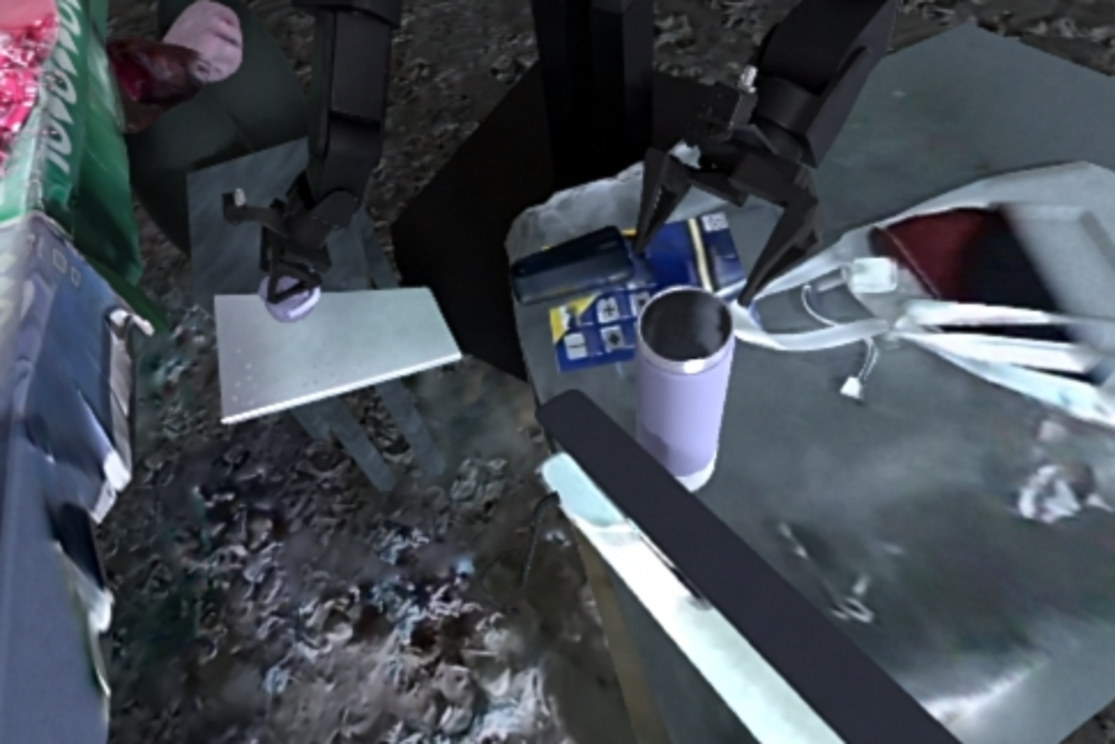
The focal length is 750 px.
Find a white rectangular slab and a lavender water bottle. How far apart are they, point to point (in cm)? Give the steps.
White rectangular slab: pixel (268, 381), depth ≈ 99.6 cm
Lavender water bottle: pixel (673, 325), depth ≈ 55.5 cm
Difference in the image plane ≈ 44.6 cm
Depth difference = 99.6 - 55.5 = 44.1 cm
Distance = √(difference in the image plane² + depth difference²) = √(44.6² + 44.1²) = 62.7 cm
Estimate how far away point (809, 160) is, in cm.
57.9
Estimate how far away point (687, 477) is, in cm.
63.7
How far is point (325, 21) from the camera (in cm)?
80.8
